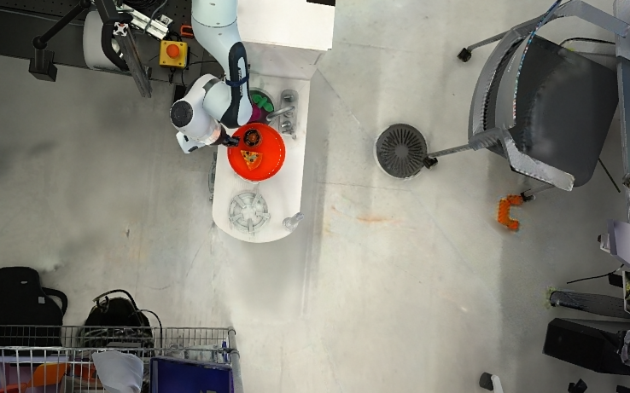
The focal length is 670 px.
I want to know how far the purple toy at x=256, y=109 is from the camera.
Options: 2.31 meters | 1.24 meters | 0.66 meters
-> 2.31 meters
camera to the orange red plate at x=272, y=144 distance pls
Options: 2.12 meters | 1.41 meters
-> 2.12 meters
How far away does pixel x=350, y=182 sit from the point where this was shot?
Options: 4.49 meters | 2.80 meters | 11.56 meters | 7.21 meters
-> 2.80 meters
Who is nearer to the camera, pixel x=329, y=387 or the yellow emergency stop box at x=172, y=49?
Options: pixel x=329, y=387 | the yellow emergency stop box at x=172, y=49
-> the yellow emergency stop box at x=172, y=49
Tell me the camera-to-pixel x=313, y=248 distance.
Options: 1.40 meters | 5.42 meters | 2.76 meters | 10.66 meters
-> 2.76 meters
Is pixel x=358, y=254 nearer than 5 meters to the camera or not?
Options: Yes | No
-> Yes
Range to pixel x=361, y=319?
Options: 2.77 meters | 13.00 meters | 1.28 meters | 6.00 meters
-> 2.77 meters
